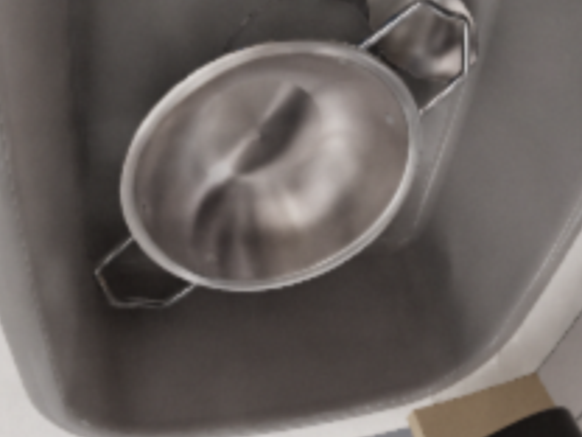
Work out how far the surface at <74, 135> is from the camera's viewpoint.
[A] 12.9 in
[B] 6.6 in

[B] 6.6 in

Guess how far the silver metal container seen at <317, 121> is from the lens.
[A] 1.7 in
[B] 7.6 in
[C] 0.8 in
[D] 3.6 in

[B] 7.6 in

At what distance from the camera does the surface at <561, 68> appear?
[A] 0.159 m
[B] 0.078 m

[A] 0.159 m

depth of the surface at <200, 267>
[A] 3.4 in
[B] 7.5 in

[B] 7.5 in

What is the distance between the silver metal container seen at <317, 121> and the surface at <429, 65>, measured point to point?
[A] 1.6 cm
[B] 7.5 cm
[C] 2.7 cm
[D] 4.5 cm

[D] 4.5 cm

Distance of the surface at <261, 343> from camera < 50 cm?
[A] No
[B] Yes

[B] Yes

